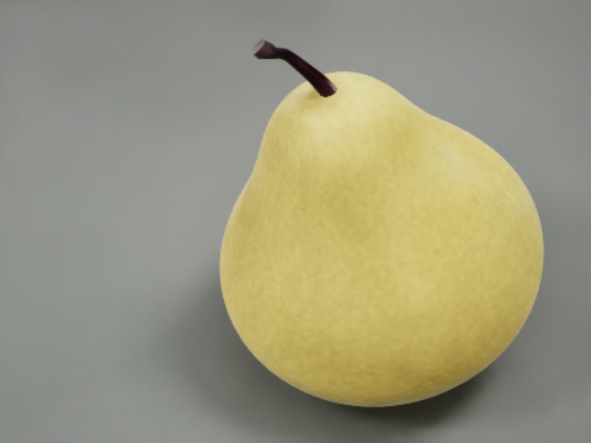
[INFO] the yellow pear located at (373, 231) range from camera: 632mm
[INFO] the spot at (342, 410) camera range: 675mm
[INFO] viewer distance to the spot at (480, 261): 640mm
